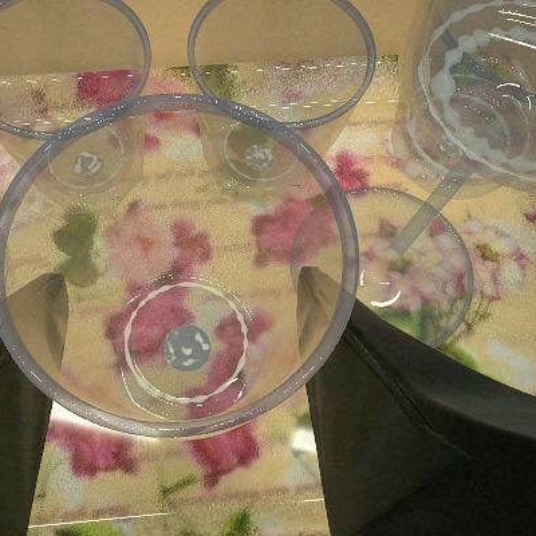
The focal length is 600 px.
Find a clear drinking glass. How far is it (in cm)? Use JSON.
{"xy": [186, 224], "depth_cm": 14.8}
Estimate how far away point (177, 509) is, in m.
0.216
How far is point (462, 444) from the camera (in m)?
0.063
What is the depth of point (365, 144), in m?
0.272
